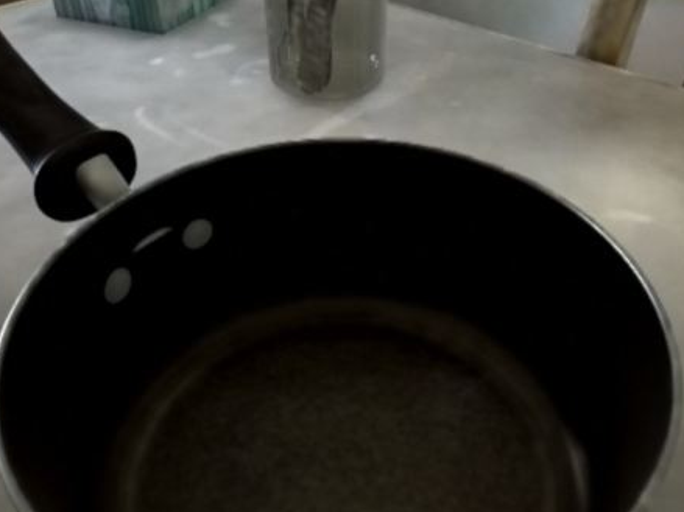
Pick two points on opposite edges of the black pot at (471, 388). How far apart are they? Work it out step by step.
Physical size ~ 16.9 cm
Opposite edges: (14, 305), (663, 305)
Size in the image = 663 - 14 = 649 px
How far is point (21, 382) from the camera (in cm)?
16.1
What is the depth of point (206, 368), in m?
0.246
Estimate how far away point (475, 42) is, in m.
0.510
